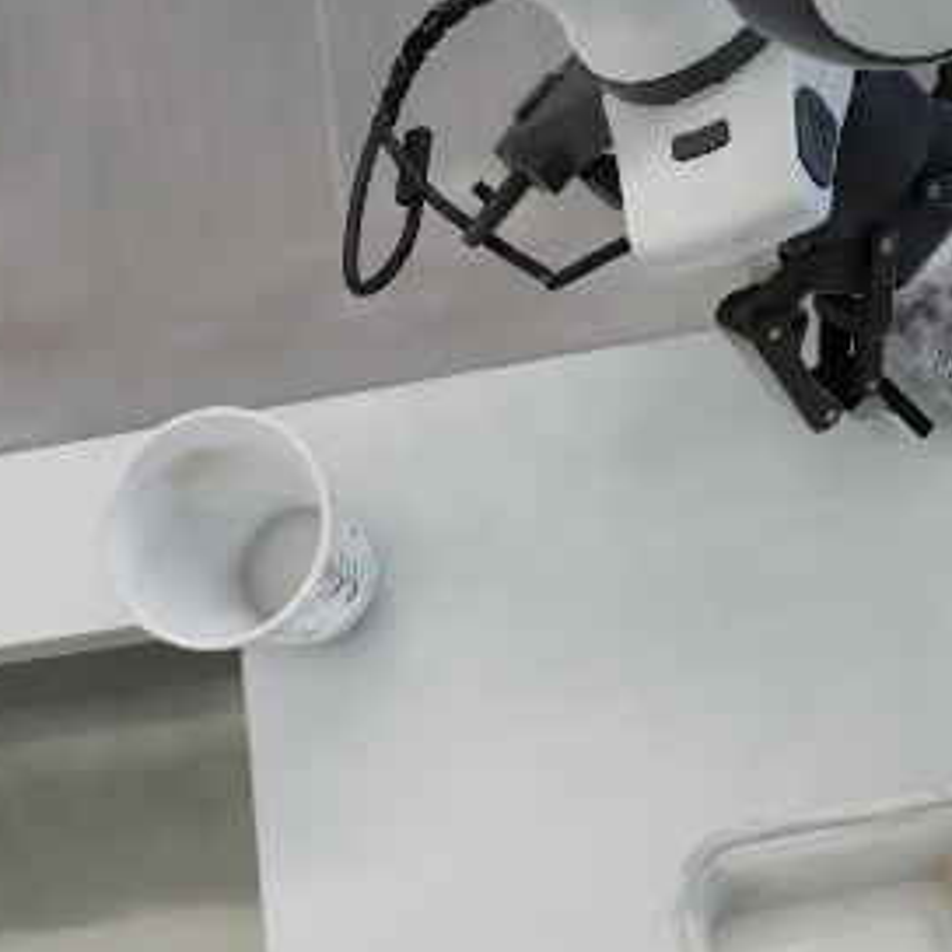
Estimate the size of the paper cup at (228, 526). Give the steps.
True size ~ 9.5 cm
Endpoints: (101, 540), (349, 514)
Size in pixels = sqrt((349 - 101)**2 + (540 - 514)**2) = 249 px
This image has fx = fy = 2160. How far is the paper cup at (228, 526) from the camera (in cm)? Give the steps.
Distance = focal length * true size / size in pixels = 2160 * 9.5 / 249 = 82.4 cm
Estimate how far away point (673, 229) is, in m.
0.67
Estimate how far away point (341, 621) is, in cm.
87.5
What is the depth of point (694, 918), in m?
0.72
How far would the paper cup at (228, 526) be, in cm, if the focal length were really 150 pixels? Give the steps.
Distance = focal length * true size / size in pixels = 150 * 9.5 / 249 = 5.7 cm
